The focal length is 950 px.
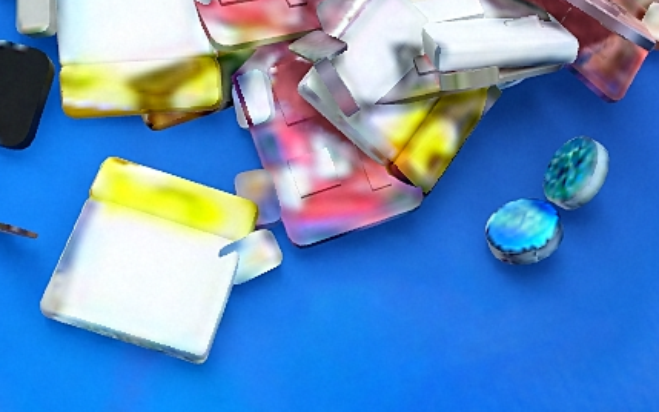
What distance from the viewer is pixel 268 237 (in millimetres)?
110

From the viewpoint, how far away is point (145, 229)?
108mm

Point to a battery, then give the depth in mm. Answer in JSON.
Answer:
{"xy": [140, 275], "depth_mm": 105}

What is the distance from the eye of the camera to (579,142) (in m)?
0.120

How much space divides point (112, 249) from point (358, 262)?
0.029 metres

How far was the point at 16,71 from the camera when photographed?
0.113 meters

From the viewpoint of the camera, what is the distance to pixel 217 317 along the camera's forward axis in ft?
0.344

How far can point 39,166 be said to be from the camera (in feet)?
0.371

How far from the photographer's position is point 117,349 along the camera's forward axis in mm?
105

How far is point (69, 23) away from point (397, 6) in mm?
39

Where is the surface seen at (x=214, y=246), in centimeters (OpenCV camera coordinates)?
(-1.3, 0.5, 10.8)

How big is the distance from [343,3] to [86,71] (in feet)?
0.106

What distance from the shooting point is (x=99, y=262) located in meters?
0.105

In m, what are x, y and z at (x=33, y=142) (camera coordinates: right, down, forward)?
(-0.035, -0.007, 0.114)
